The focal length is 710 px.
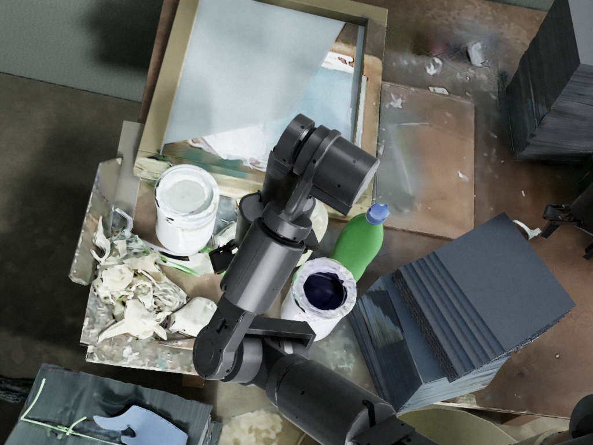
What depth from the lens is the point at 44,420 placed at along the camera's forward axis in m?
1.345

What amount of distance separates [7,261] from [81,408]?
91.5 cm

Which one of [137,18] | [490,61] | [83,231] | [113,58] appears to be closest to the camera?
[83,231]

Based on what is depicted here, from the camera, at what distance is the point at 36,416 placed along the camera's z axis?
1.346 metres

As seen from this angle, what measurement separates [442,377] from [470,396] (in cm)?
22.8

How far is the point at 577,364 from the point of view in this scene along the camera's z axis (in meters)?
1.386

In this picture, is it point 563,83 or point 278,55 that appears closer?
point 563,83

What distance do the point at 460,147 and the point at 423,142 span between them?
0.274ft

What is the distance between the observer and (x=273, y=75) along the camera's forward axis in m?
1.565

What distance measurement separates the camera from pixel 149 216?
137.7 centimetres

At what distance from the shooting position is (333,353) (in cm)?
131.5

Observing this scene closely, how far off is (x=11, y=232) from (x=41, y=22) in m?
0.644

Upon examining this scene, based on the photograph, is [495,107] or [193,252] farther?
[495,107]

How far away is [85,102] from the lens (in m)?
2.412

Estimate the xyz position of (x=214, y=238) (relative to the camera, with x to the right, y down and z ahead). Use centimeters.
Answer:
(-15.9, 3.1, 137.7)

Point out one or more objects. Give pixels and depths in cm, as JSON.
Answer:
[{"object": "crumpled rags", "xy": [142, 288], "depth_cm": 128.8}, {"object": "brown board", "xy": [434, 161], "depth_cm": 153.9}, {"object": "white jar", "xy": [192, 234], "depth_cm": 126.3}, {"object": "paint jar", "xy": [312, 292], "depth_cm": 127.3}, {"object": "grey board offcut", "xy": [109, 178], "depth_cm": 137.1}]

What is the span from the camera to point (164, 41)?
1570 mm

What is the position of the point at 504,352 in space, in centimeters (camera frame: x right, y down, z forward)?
(32.2, 20.0, 110.0)
